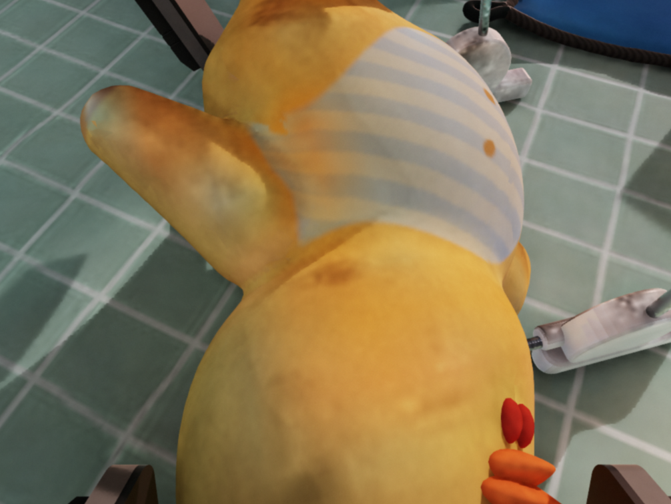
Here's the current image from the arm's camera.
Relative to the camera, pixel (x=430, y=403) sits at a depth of 9 centimetres.
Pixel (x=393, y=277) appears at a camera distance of 10 centimetres.
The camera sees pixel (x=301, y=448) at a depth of 8 centimetres.
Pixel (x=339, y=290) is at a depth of 10 centimetres.
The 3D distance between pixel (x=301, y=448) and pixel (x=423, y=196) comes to 6 centimetres.
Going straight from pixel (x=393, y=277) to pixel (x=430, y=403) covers 3 centimetres.
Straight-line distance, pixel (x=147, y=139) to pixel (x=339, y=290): 6 centimetres.
